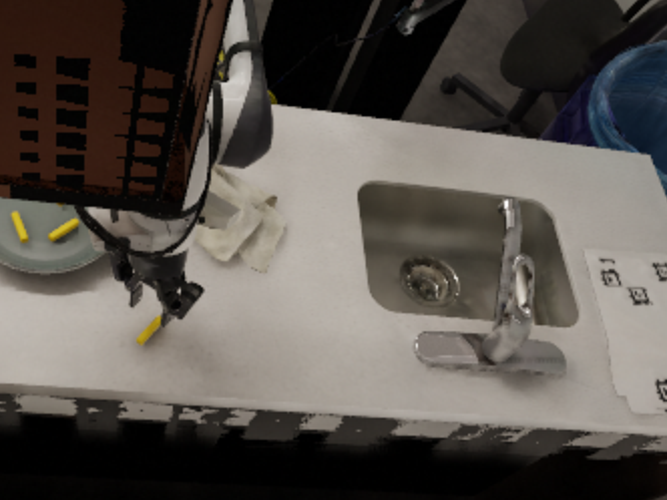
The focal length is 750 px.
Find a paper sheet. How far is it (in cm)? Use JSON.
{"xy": [651, 314], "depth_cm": 128.8}
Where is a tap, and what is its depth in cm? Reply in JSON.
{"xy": [511, 227], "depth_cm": 114.3}
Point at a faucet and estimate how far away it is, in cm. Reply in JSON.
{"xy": [453, 342], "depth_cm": 116.3}
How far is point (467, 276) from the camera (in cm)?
144.5
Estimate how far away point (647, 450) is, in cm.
115.9
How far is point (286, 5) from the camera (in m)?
2.163
